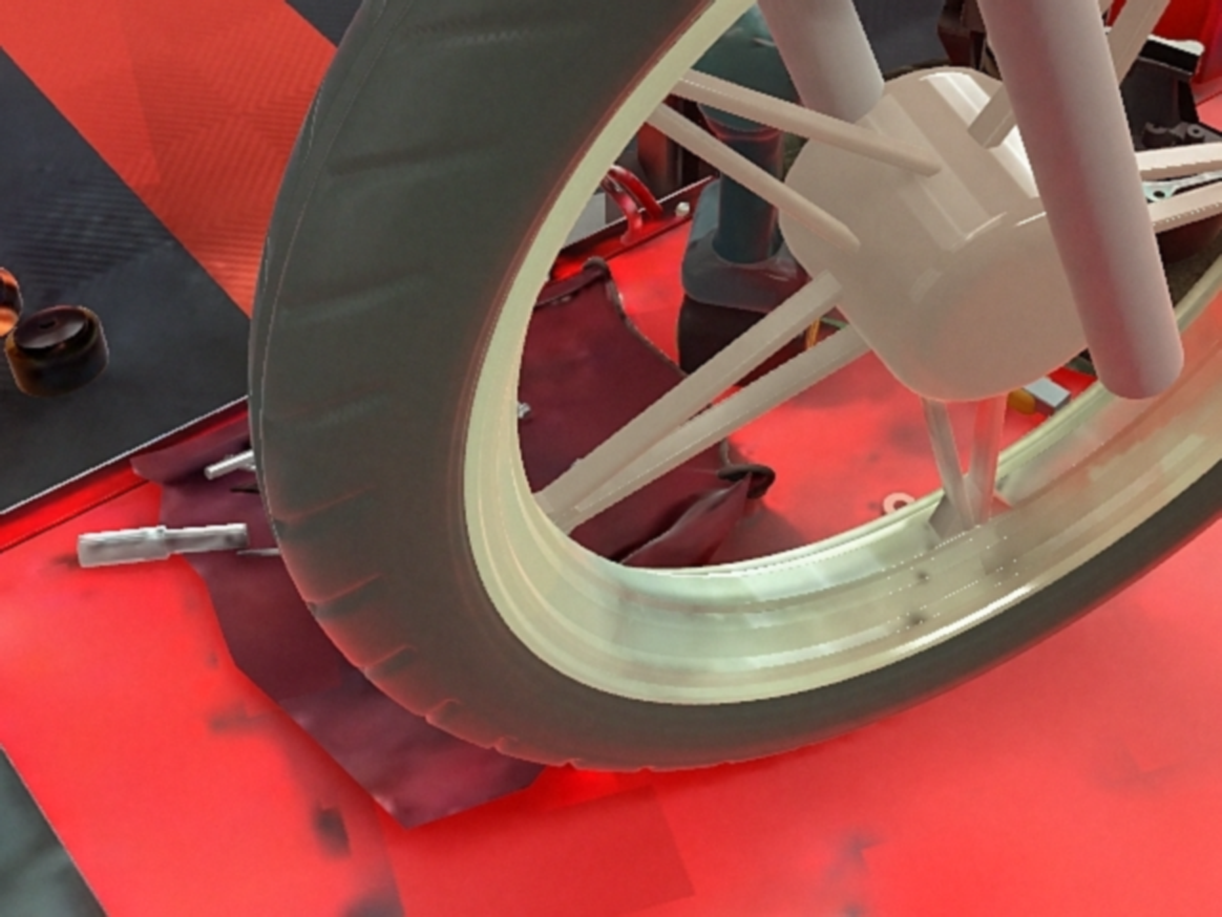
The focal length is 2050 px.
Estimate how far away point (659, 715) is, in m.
0.88
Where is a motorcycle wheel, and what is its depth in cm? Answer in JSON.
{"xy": [600, 652], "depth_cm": 83.6}
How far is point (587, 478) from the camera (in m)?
0.82
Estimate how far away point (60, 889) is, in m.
0.92
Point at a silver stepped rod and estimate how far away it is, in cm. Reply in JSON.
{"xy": [214, 537], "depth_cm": 106.4}
